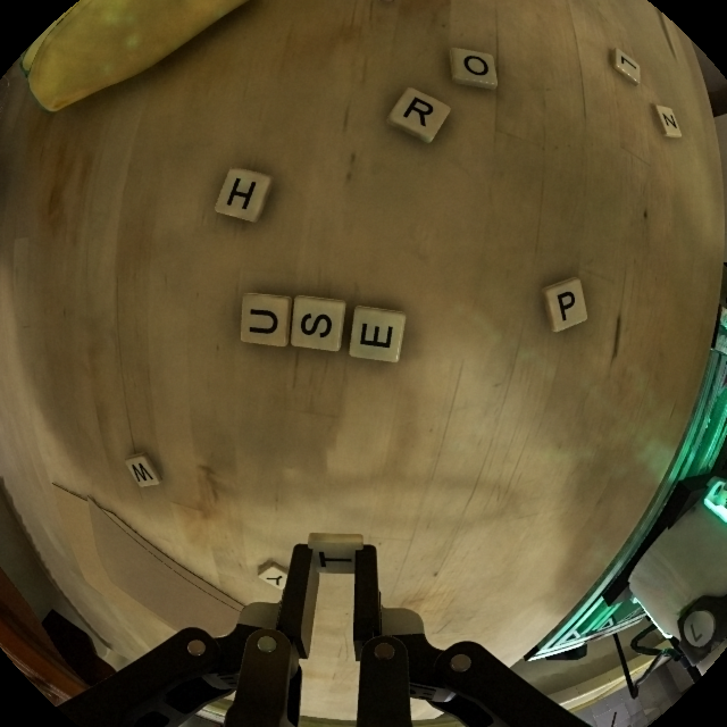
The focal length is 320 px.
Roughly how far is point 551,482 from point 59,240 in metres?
0.301

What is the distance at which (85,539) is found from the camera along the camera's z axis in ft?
0.556

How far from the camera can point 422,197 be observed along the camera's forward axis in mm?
107

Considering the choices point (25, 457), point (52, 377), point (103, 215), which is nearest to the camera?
point (103, 215)

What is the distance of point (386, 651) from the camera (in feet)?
0.179

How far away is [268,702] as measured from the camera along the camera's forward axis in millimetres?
39

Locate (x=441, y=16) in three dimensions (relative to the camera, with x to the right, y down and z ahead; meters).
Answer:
(0.036, -0.160, 0.079)

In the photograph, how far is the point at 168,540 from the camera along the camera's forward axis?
0.160m

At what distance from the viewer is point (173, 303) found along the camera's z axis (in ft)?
0.391

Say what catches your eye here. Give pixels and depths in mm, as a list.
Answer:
- brown paper (101, 536): 164 mm

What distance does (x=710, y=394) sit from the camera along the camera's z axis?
0.530 feet

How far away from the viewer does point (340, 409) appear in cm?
13.1

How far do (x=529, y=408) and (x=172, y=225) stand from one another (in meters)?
0.177

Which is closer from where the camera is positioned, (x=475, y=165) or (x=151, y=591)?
(x=475, y=165)

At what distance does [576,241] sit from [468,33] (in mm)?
110

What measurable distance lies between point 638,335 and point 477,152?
0.391ft

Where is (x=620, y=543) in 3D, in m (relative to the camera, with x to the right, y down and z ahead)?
(0.201, 0.140, 0.162)

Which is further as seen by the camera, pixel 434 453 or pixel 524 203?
pixel 434 453
